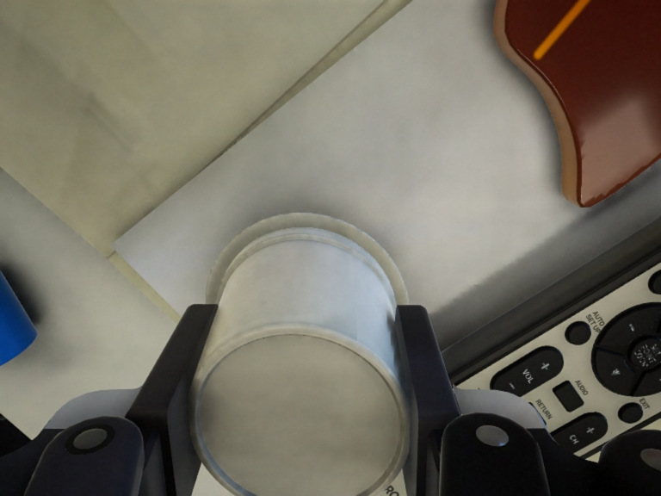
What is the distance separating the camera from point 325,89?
0.138m

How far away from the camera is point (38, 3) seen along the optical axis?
0.435 ft

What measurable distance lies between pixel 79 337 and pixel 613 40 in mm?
211

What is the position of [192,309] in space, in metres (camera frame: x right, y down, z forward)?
(-0.028, 0.012, 0.102)

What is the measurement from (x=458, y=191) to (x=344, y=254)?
0.052 metres

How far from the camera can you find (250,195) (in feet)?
0.485

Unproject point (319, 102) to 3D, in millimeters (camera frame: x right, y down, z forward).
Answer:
(-3, -39, 139)

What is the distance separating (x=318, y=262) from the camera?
104 mm

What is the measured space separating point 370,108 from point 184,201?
0.059 m

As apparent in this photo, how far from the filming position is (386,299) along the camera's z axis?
11.2 cm

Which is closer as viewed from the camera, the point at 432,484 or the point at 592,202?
the point at 432,484

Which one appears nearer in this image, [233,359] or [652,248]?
[233,359]

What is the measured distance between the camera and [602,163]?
135 mm

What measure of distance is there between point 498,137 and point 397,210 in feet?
0.114

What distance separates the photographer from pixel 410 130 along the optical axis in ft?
0.468

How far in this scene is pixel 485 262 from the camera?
157 millimetres

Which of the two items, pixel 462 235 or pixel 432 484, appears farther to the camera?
pixel 462 235

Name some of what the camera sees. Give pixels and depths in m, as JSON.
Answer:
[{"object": "small white cup", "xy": [265, 364], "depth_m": 0.082}]
